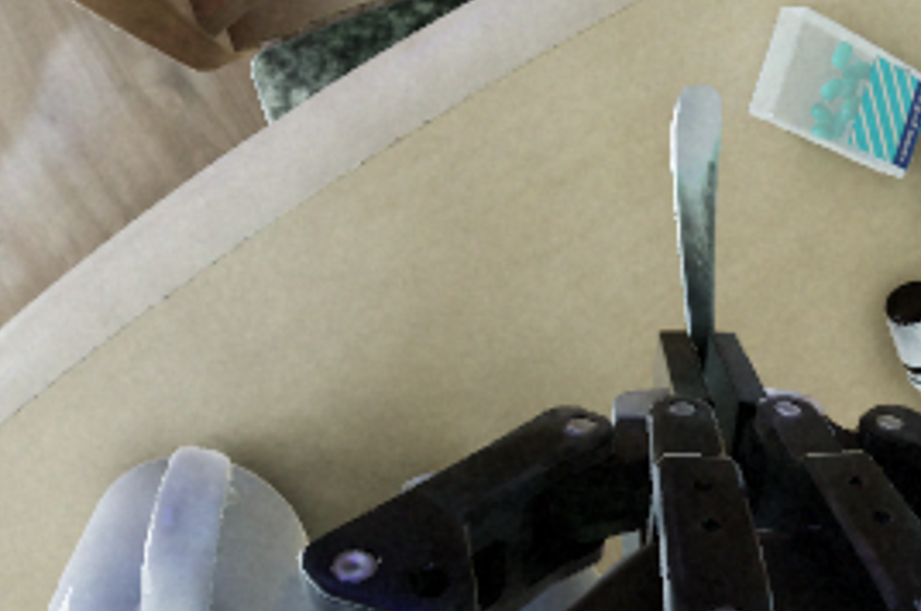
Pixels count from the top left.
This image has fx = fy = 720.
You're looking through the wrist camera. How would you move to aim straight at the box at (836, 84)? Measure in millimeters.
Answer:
67 millimetres right, 65 millimetres up
